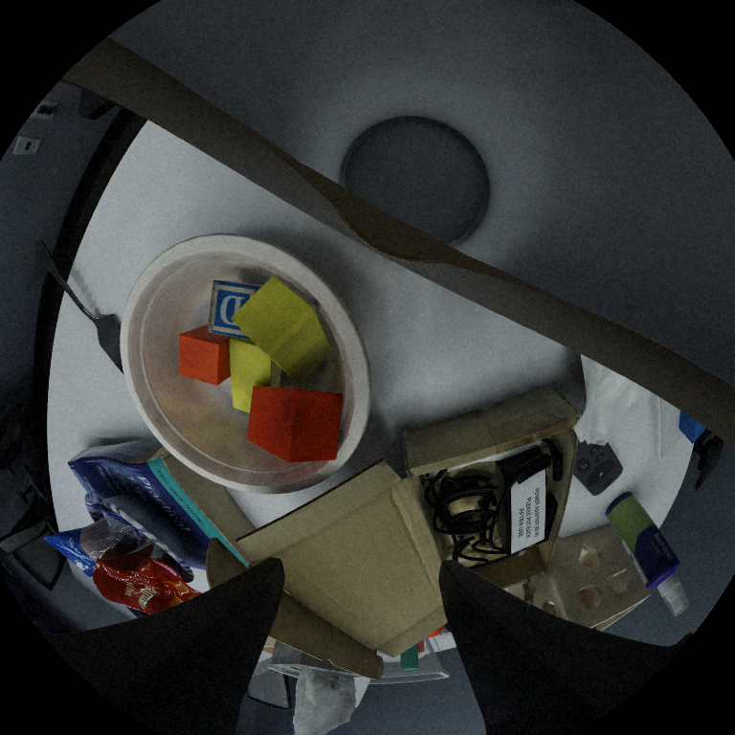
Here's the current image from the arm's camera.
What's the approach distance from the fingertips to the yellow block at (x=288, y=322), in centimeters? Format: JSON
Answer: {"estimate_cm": 5.4}
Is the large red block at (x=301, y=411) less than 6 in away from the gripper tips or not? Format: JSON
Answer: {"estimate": true}
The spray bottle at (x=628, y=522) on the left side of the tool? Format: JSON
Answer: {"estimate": false}
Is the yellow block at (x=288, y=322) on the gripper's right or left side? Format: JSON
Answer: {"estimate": "left"}
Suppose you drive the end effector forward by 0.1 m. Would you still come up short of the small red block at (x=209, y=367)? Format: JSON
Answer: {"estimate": false}
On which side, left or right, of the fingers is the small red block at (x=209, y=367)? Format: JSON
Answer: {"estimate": "left"}
